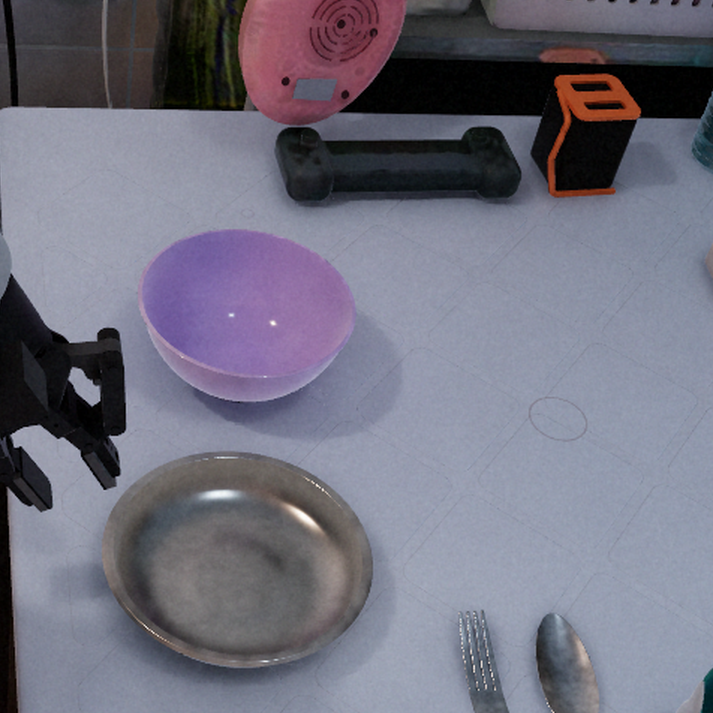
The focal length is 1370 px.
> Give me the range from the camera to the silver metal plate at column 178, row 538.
approximately 88.0 centimeters
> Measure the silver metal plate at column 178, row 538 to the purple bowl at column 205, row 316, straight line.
approximately 19.7 centimeters
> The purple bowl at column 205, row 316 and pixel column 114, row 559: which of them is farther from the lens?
the purple bowl at column 205, row 316
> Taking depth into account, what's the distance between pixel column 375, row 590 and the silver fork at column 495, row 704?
approximately 10.6 centimeters
